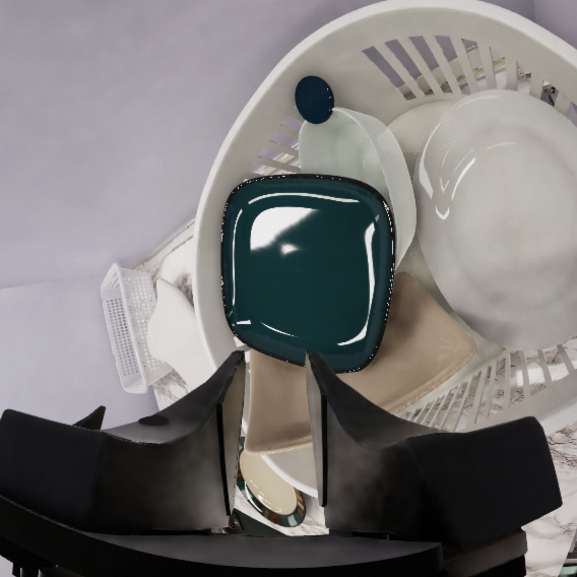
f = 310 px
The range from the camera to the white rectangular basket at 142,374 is 67 centimeters.
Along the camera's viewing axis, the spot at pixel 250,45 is 21 centimeters out.
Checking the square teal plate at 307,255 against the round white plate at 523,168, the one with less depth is the round white plate.
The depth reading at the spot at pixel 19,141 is 21 centimeters.
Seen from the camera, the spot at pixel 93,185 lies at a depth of 37 centimeters.
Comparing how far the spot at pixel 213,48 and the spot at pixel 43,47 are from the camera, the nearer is the spot at pixel 43,47.
